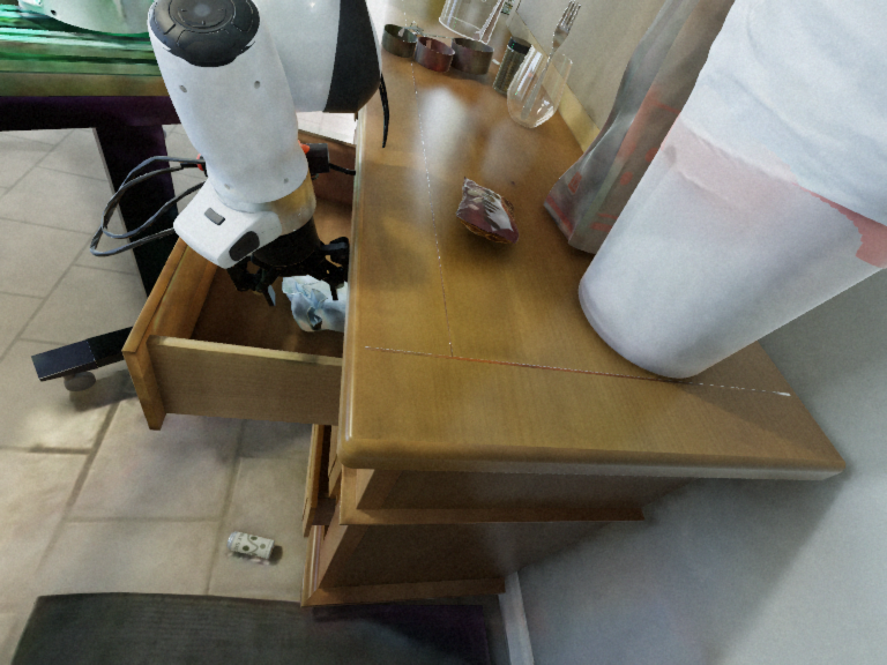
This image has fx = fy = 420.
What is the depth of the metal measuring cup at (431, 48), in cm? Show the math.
Real size ≈ 20.5 cm
Edges: (382, 33), (489, 66)
Apparent size = √((489 − 382)² + (66 − 33)²) = 112 px
Distance = focal length × real size ÷ apparent size = 420 × 20.5 ÷ 112 = 76.9 cm
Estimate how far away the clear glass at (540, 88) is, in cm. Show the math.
Real size ≈ 8.2 cm
Edges: (515, 75), (559, 98)
Apparent size = √((559 − 515)² + (98 − 75)²) = 50 px
Distance = focal length × real size ÷ apparent size = 420 × 8.2 ÷ 50 = 68.9 cm
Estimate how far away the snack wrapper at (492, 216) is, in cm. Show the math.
Real size ≈ 6.8 cm
Edges: (461, 200), (518, 230)
Apparent size = √((518 − 461)² + (230 − 200)²) = 64 px
Distance = focal length × real size ÷ apparent size = 420 × 6.8 ÷ 64 = 44.6 cm
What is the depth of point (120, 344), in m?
1.038
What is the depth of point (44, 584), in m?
0.822
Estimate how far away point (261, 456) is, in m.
1.098
